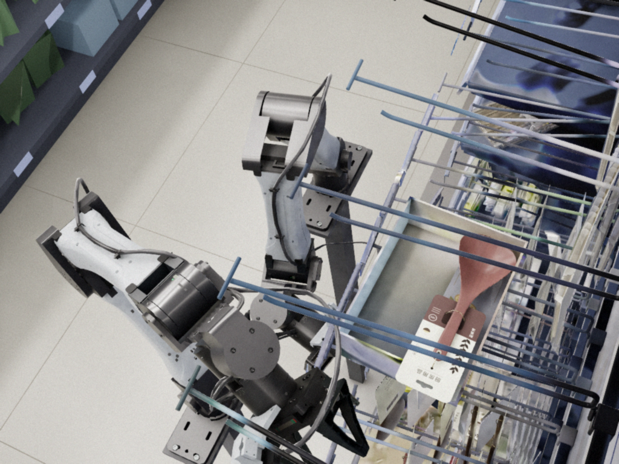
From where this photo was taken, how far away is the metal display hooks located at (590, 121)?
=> ~1.20 meters
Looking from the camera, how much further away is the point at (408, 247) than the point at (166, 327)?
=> ~0.30 meters
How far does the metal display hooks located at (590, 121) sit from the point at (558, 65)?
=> ~0.41 meters
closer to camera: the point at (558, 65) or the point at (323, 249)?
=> the point at (558, 65)
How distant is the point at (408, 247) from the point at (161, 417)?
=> ~1.40 meters
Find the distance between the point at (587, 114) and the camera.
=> ~1.21 meters
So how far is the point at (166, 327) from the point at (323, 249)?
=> ~1.73 meters
